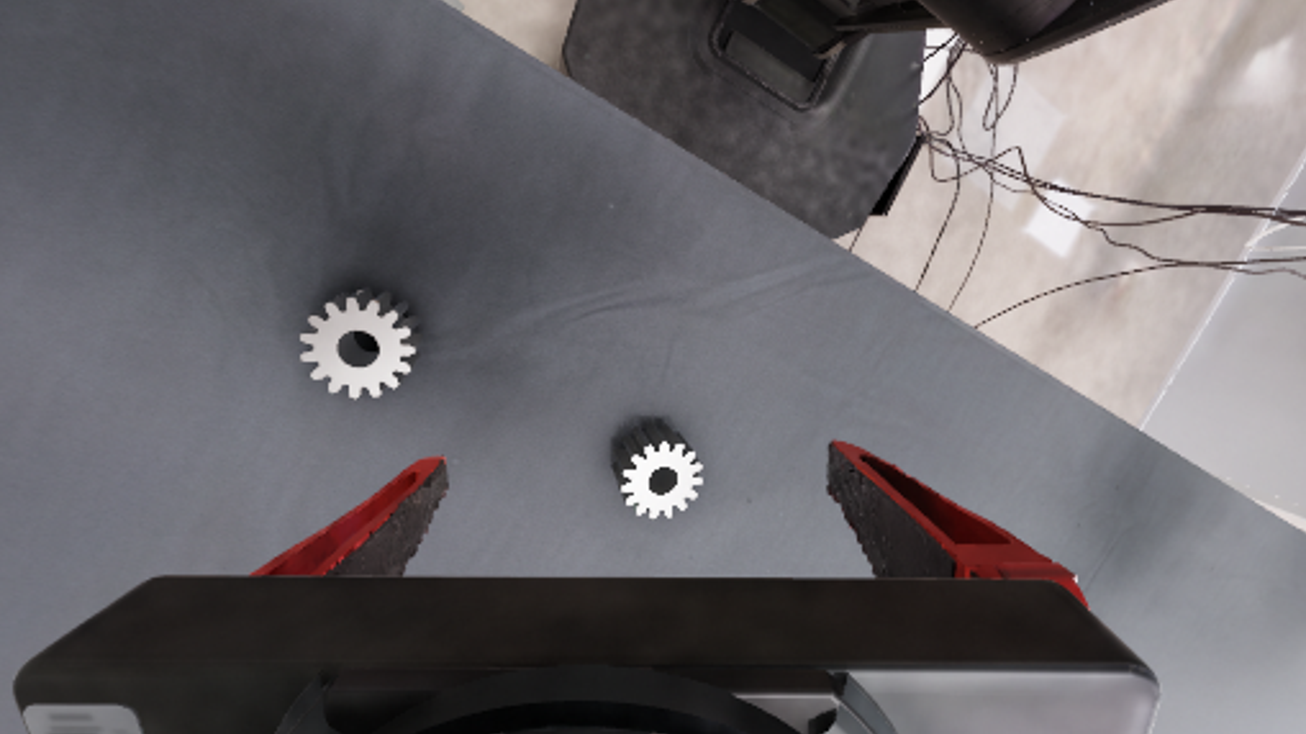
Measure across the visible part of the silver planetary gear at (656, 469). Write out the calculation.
Real span ≈ 4.4 cm
Opposite edges: (635, 426), (674, 505)
Apparent span = √((674 - 635)² + (505 - 426)²) = 88 px
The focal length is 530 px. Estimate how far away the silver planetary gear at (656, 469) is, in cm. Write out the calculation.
Distance = focal length · real span / apparent span = 530 · 4.4 / 88 = 26.5 cm
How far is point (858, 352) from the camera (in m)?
0.306
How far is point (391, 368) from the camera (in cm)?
21.9
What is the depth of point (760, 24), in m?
0.833
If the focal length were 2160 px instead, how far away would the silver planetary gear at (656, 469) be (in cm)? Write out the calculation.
Distance = focal length · real span / apparent span = 2160 · 4.4 / 88 = 108.0 cm
